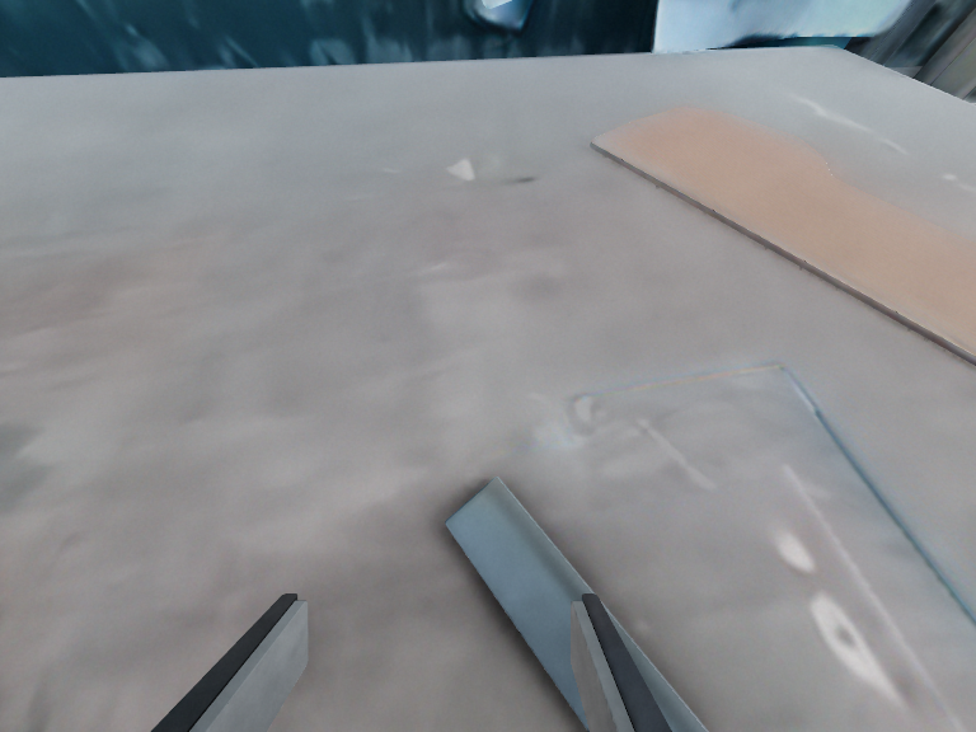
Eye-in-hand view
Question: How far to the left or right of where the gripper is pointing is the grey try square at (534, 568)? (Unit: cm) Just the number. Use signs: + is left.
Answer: -3

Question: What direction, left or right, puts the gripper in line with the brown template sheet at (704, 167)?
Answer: right

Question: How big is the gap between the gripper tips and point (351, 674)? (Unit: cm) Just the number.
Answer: 7

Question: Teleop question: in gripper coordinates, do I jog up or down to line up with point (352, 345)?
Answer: up

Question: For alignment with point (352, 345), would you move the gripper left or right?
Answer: left

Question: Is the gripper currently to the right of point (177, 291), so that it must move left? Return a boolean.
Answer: true

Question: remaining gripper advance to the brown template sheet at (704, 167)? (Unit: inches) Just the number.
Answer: 9

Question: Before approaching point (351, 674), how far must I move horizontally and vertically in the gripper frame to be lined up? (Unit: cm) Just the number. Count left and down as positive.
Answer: [4, 5]

